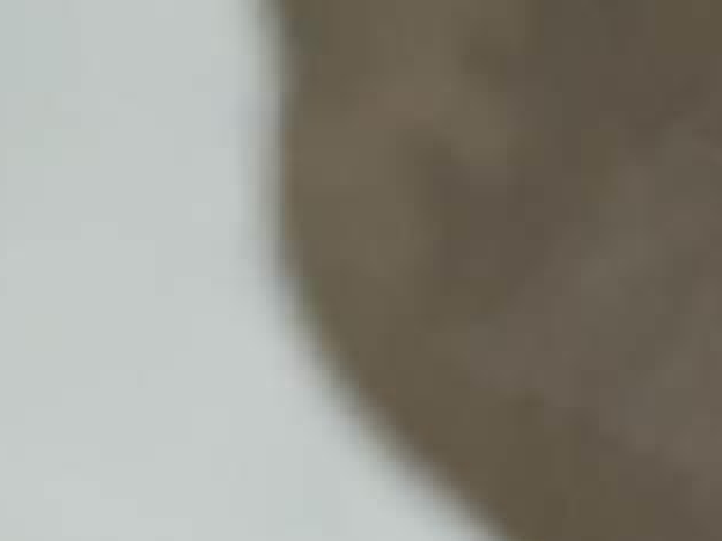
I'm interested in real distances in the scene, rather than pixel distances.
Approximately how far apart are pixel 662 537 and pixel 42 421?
12.1cm

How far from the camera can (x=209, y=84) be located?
1.096 feet

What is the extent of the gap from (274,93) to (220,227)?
0.033m

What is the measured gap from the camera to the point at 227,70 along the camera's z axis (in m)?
0.335

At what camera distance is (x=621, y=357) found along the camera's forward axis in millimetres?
305

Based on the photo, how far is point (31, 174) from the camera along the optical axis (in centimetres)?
32.7

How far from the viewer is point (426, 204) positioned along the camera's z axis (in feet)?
1.051

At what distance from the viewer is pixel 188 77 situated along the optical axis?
0.335 m

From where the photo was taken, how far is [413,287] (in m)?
0.313

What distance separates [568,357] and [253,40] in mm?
97

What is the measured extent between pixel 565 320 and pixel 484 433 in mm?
29

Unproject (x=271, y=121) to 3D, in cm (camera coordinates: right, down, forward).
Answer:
(-1.9, -3.1, 33.0)

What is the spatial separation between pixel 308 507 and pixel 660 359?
74mm

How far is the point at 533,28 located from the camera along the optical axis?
336 mm

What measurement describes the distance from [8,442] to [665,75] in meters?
0.154

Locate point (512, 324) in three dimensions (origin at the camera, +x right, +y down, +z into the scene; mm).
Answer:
(30, 11, 309)

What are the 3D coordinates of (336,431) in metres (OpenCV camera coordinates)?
(-0.005, 0.031, 0.301)

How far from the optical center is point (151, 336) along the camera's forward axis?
1.020ft
